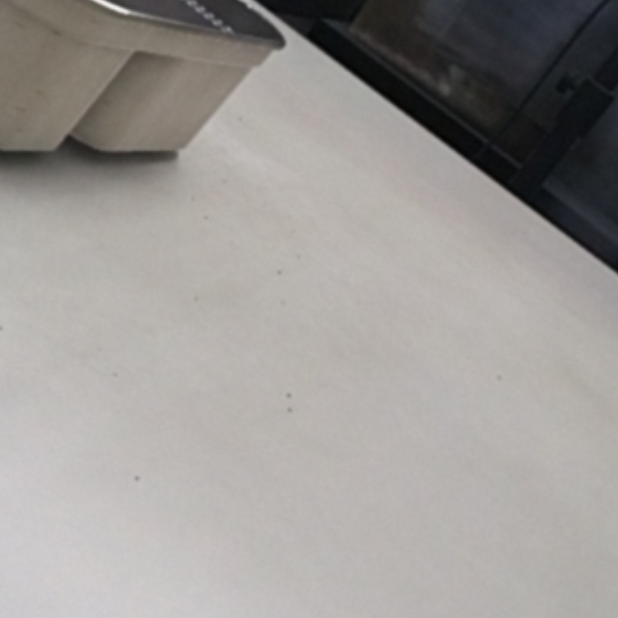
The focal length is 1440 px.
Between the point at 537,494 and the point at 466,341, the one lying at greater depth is the point at 466,341.
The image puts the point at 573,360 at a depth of 75.6 centimetres.
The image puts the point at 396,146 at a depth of 98.7 centimetres.
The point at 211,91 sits 57.9 centimetres from the camera.
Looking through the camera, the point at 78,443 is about 33.9 centimetres away.
